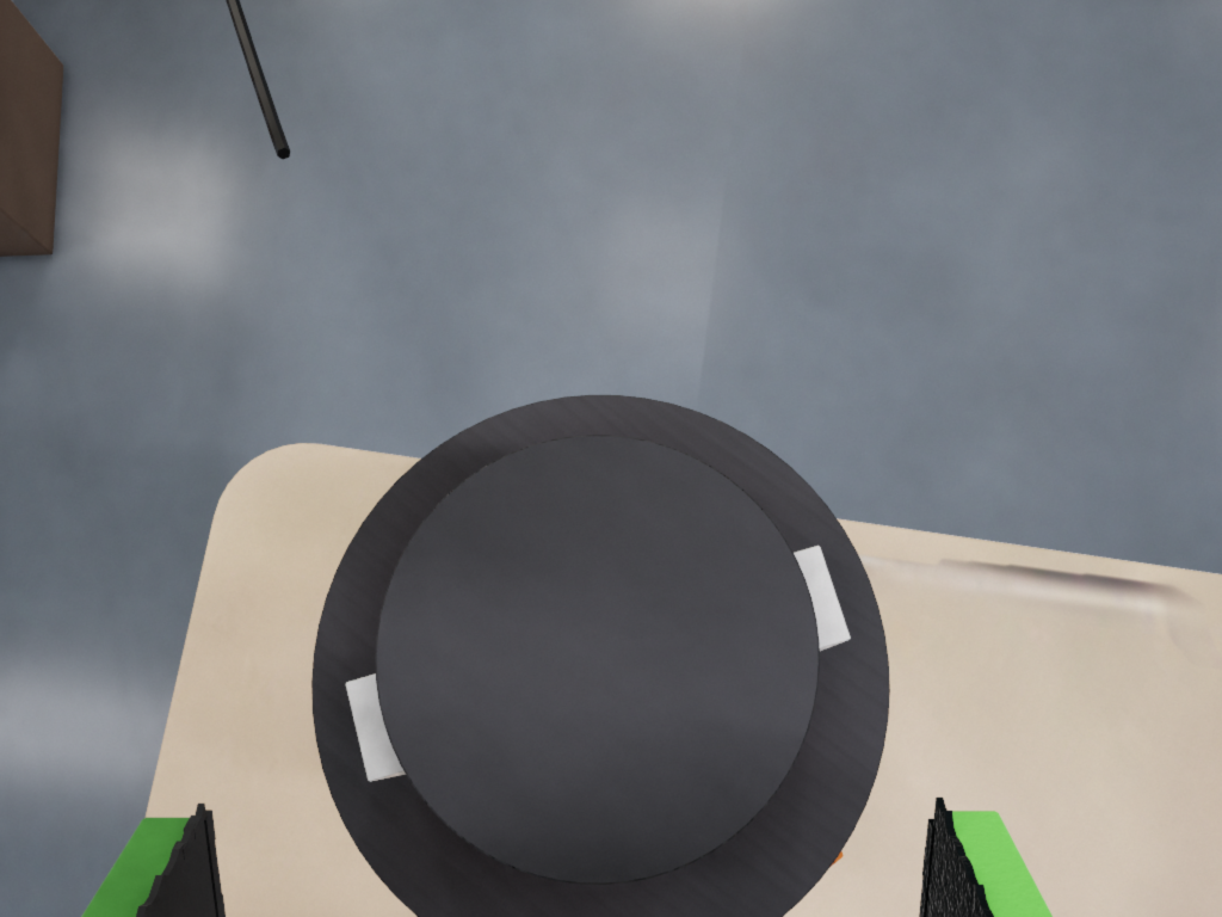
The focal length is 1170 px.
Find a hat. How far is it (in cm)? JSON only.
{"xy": [721, 705], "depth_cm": 18.3}
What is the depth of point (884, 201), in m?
1.470
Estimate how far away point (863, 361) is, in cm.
142.2
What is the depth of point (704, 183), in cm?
147.5
